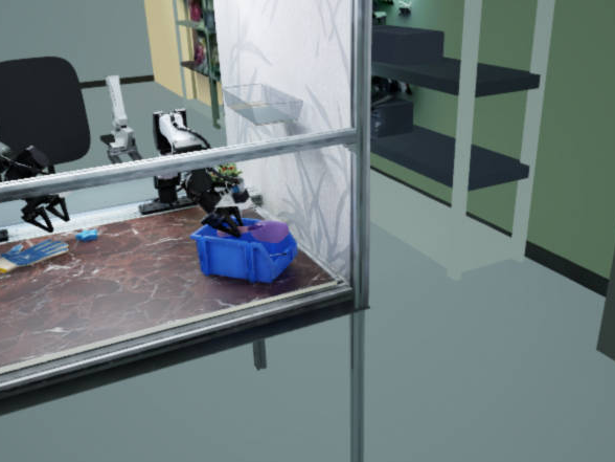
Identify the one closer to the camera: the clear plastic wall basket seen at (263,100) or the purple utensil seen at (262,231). purple utensil
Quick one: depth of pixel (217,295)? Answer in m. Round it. 1.5
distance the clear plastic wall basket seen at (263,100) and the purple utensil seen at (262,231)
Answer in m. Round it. 0.6
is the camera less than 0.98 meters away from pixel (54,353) No.
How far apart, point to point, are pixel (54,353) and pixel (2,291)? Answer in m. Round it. 0.4
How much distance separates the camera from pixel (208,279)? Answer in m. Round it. 1.6
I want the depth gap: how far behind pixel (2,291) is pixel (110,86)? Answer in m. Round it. 1.0
